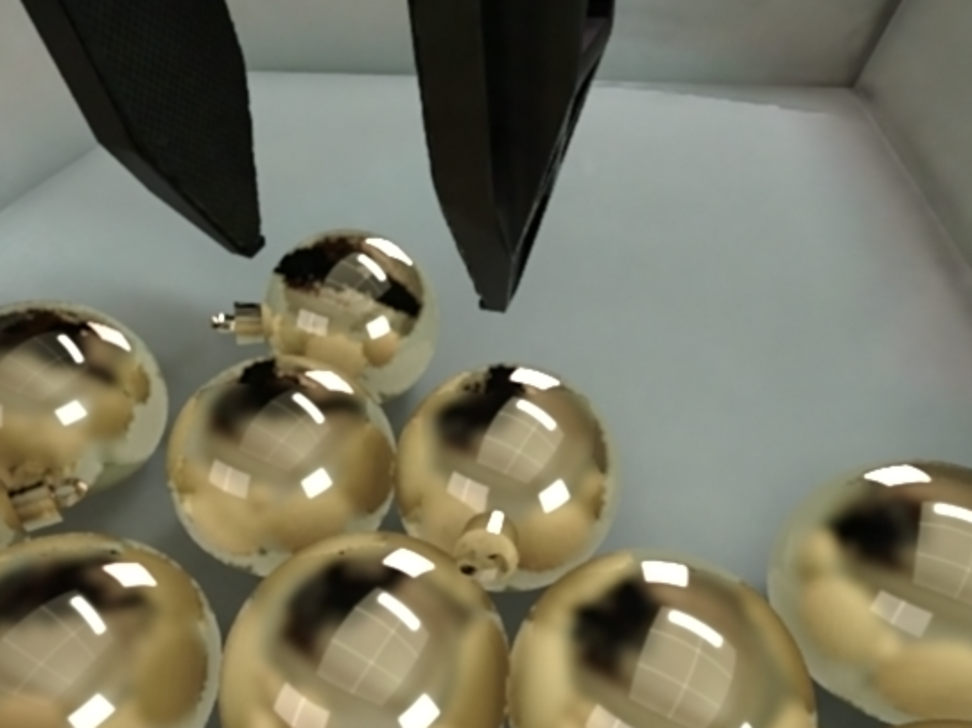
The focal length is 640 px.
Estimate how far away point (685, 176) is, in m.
0.183
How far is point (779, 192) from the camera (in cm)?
17.6
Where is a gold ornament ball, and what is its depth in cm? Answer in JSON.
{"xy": [341, 273], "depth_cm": 10.1}
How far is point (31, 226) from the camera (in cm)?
17.2
